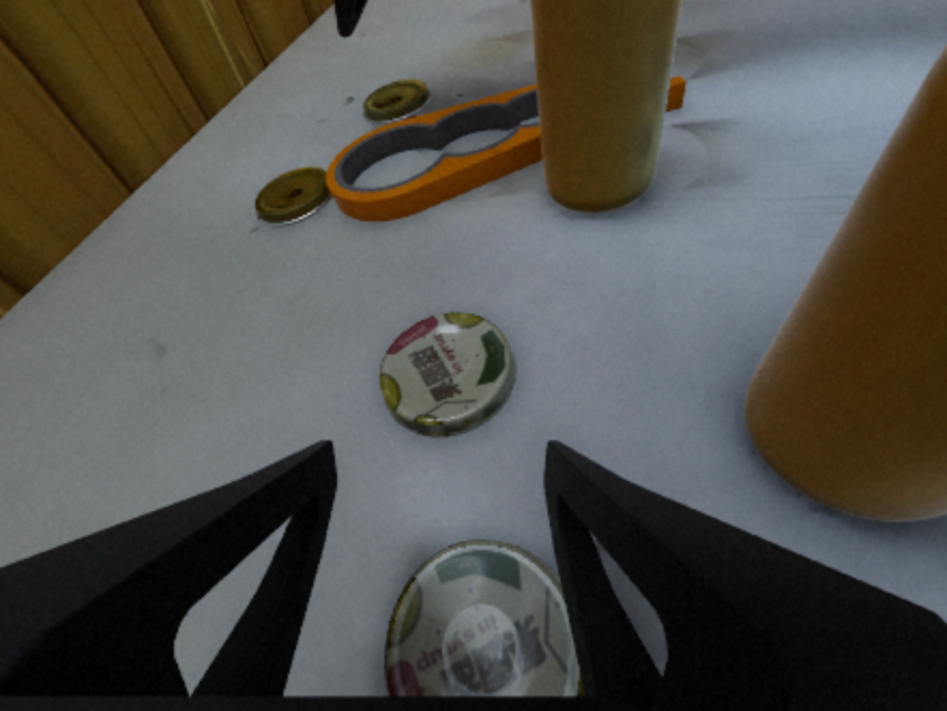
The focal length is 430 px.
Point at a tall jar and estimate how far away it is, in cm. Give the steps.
Pixel: (593, 56)
Opposite edges: (533, 23), (678, 23)
Span in the image = 678 − 533 = 145 px
True span ≈ 5.4 cm
Distance = focal length × true span ÷ span in the image = 430 × 5.4 ÷ 145 = 16.0 cm
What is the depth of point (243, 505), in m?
0.07
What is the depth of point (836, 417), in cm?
9.9
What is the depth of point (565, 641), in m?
0.11
